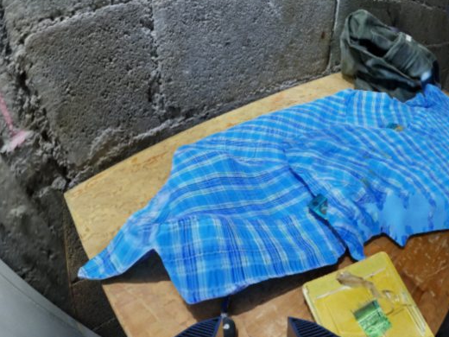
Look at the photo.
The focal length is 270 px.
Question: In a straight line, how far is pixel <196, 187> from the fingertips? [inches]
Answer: My estimate: 6.5 inches.

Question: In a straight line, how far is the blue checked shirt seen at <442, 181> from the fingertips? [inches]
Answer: My estimate: 12.5 inches.

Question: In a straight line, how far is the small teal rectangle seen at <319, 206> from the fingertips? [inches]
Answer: My estimate: 6.6 inches.

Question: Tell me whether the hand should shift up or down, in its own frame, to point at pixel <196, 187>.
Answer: To aim directly at pixel <196, 187>, the end effector must shift, in its own frame, up.

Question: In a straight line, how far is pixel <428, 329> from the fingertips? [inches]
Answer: My estimate: 7.1 inches.

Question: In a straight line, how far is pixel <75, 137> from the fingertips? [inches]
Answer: My estimate: 13.1 inches.

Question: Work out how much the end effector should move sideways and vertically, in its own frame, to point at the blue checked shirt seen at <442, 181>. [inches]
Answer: Shift 10.2 inches to the right and 4.2 inches up.

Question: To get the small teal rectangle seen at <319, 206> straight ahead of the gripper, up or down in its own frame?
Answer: In the gripper's own frame, the vertical direction toward the small teal rectangle seen at <319, 206> is up.

